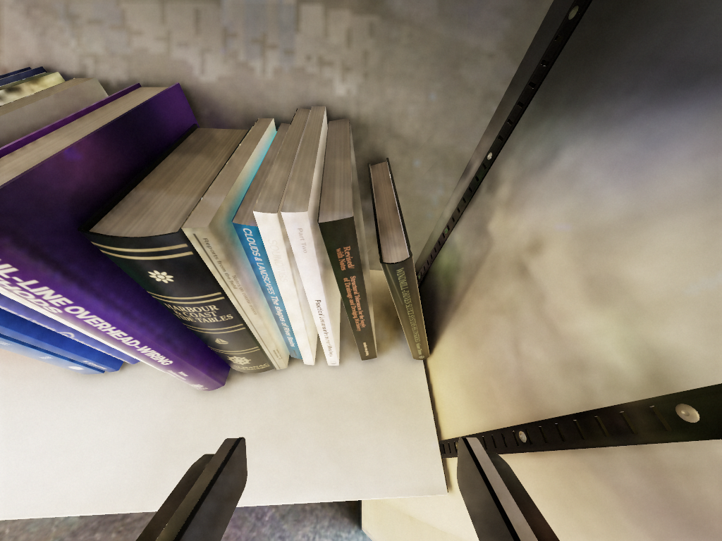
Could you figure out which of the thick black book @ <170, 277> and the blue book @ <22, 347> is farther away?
The blue book.
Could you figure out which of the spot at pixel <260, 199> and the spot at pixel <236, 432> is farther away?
The spot at pixel <236, 432>.
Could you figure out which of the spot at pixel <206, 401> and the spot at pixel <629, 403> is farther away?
The spot at pixel <206, 401>.
